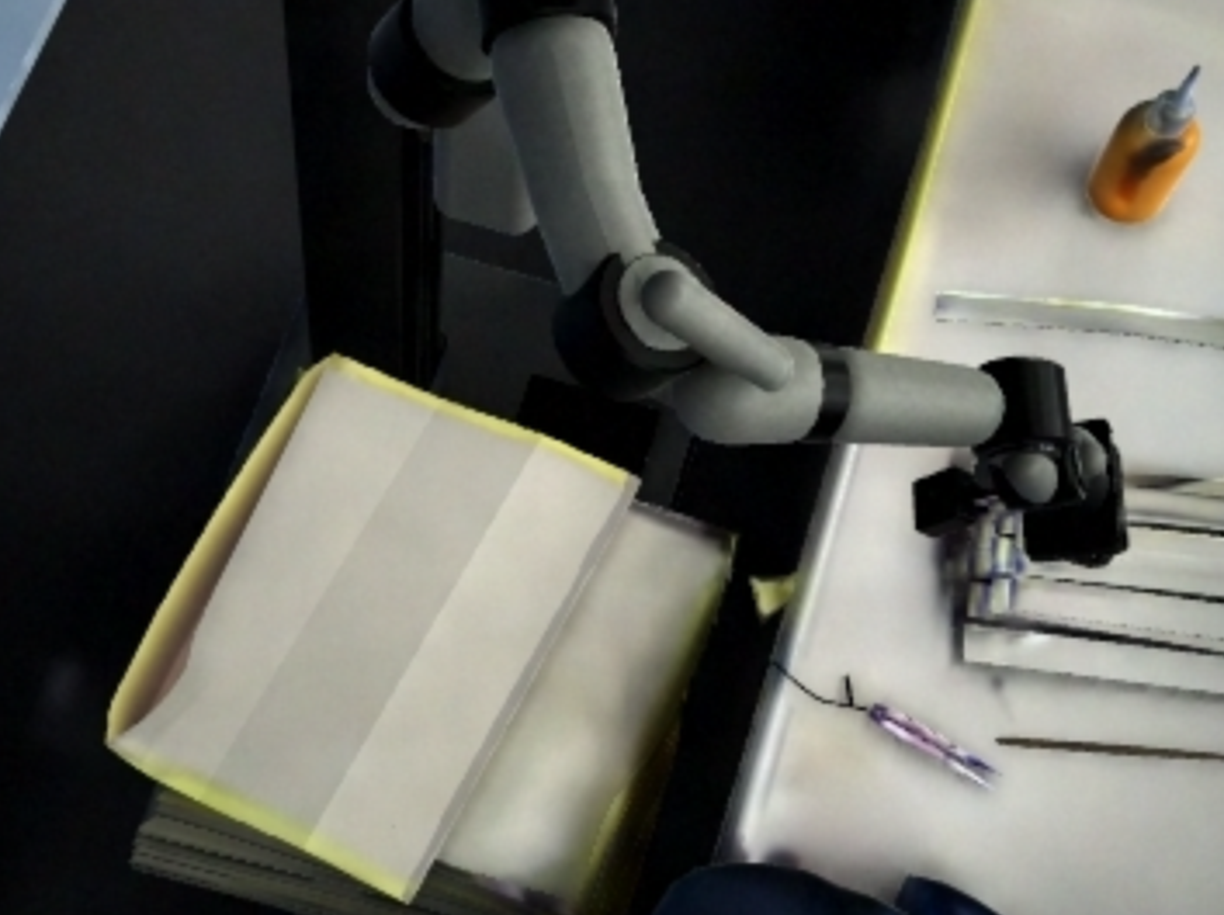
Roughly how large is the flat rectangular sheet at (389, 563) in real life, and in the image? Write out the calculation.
Physical size ≈ 41.5 cm
Opposite edges: (246, 824), (474, 410)
Size in the image = √((474 − 246)² + (824 − 410)²) = 473 px
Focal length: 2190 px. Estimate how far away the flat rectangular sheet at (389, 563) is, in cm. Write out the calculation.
Depth = focal length × physical size ÷ size in the image = 2190 × 41.5 ÷ 473 = 192.1 cm
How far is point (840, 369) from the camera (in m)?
1.364
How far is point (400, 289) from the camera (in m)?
2.081
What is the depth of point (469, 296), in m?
2.503
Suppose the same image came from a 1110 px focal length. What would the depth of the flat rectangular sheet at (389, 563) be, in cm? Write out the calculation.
Depth = focal length × physical size ÷ size in the image = 1110 × 41.5 ÷ 473 = 97.4 cm
